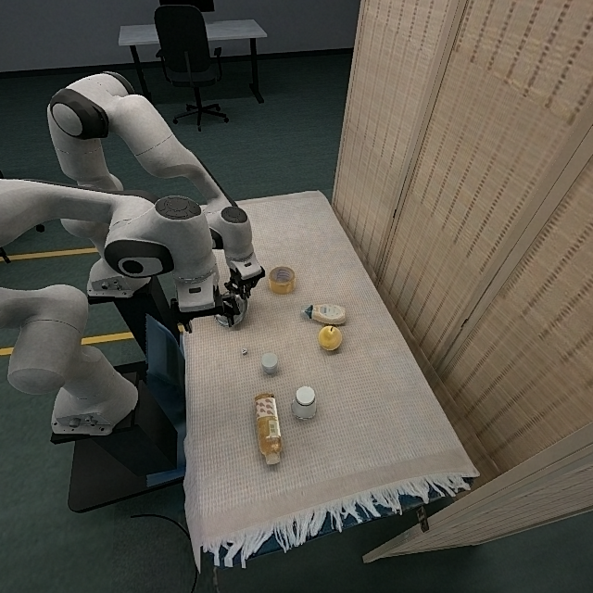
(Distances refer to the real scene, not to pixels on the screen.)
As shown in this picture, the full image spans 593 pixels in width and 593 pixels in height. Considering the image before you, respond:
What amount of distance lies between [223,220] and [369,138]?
0.742 m

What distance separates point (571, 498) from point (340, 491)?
48.3cm

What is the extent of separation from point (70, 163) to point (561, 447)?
114.5 centimetres

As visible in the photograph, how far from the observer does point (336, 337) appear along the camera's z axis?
3.607 feet

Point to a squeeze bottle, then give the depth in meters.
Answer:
(330,309), 1.203 meters

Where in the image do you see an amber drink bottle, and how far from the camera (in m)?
[268,418], 0.932 m

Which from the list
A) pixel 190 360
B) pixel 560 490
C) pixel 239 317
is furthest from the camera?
pixel 239 317

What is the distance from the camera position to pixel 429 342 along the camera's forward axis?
1286mm

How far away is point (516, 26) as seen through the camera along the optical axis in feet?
2.324

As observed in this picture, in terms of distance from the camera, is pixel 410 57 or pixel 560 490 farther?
pixel 410 57

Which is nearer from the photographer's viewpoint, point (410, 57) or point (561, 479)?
point (561, 479)

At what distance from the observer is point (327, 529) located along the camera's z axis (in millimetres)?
819

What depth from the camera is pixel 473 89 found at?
2.761 feet

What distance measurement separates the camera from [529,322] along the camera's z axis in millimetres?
874

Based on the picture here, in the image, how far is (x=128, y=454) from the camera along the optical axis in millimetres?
1121

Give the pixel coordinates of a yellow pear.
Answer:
(331, 339)

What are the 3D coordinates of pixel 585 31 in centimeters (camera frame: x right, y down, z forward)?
(49.6, -45.6, 59.7)

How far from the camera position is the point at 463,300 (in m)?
1.053

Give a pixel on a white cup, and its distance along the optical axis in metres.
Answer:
[304,399], 0.943 metres

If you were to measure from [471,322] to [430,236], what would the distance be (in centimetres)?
30.1

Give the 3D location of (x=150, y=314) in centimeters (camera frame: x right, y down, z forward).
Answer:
(-58.1, 7.2, 138.3)
